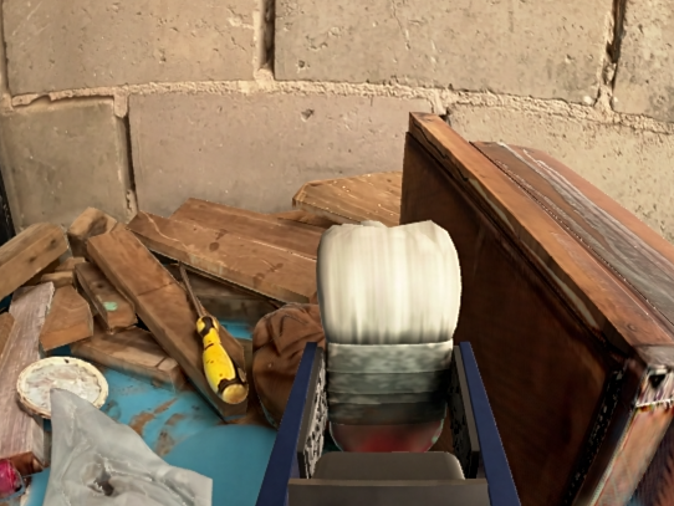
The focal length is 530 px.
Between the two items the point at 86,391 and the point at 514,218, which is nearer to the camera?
the point at 514,218

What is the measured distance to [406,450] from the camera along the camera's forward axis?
0.183 metres

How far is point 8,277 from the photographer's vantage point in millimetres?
573

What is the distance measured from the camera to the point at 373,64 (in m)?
0.602

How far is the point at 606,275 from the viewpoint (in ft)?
0.618

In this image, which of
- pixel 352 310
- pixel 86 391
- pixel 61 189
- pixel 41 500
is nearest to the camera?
pixel 352 310

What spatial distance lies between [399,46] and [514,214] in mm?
418

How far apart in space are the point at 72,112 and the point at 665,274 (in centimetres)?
72.4

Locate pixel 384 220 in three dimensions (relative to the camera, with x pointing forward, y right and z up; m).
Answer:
(0.557, 0.050, 0.034)

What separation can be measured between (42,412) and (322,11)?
51.5 centimetres

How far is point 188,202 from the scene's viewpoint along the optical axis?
2.243 ft

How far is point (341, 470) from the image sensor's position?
2.96 inches

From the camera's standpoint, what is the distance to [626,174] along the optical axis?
24.07 inches

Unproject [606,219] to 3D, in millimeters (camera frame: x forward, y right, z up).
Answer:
(289, 159, 22)

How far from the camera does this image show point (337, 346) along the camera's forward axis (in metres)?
0.171

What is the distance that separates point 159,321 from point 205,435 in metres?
0.126

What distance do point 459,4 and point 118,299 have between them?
0.496 metres

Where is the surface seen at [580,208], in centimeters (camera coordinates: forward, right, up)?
(29.9, 14.6, 2.9)

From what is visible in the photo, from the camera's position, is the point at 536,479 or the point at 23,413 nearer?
the point at 536,479

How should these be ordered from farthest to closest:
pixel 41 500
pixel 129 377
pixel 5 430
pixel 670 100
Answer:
pixel 670 100
pixel 129 377
pixel 5 430
pixel 41 500

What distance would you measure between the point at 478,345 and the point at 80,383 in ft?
1.306

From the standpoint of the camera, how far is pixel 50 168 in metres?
0.714

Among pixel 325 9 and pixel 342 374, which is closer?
pixel 342 374
